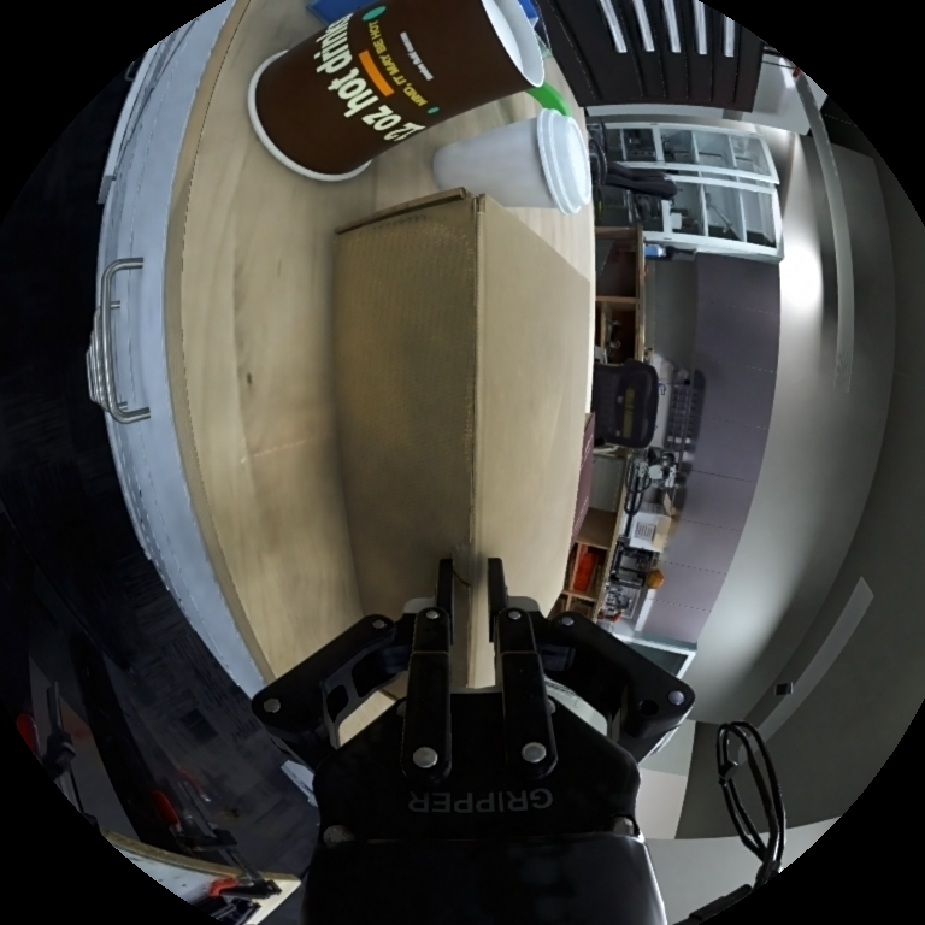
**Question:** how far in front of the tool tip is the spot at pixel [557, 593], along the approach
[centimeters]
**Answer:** 15.5 cm

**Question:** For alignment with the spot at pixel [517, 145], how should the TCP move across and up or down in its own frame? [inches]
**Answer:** 1.2 in to the right / 9.5 in up

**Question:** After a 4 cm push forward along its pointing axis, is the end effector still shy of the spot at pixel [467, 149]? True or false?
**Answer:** True

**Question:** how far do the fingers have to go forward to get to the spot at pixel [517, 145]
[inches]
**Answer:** 2.7 in

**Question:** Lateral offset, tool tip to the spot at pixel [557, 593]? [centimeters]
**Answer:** 9.6 cm to the right

